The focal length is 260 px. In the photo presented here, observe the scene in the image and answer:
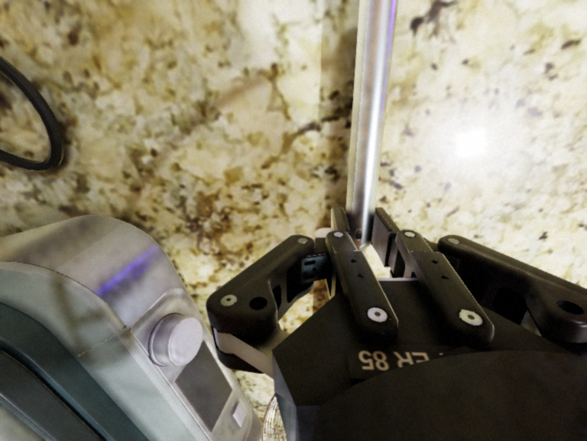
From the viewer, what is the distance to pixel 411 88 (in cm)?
15.0

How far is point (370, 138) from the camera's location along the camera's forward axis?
132mm

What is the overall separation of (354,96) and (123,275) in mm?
167

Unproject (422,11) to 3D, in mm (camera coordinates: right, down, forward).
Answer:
(67, -109, 135)

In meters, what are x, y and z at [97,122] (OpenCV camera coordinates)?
(-0.126, -0.063, 0.166)

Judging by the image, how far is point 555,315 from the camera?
0.078m

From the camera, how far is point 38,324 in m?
0.131

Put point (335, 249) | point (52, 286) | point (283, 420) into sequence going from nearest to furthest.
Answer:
point (283, 420) < point (335, 249) < point (52, 286)

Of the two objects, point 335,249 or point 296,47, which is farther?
point 296,47

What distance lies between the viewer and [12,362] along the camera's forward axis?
0.117 m

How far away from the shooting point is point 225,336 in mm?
84

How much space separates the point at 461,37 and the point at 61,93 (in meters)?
0.235

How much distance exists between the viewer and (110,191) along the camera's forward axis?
0.612 ft

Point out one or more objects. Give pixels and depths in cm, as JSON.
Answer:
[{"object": "wire skimmer", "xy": [368, 154], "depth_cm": 13.6}]

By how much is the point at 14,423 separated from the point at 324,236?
16.4cm

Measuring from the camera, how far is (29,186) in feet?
0.617

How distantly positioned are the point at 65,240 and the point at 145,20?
5.22 inches

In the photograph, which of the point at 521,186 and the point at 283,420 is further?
the point at 521,186
